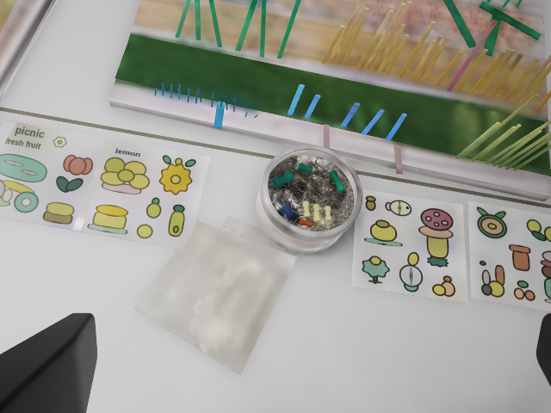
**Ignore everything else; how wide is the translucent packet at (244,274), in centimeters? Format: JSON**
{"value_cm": 6.9}

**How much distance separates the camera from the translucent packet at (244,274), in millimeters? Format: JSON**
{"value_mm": 345}

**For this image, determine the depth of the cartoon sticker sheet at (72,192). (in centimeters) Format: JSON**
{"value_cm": 36.1}

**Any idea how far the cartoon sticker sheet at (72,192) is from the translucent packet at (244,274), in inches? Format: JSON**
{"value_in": 4.7}

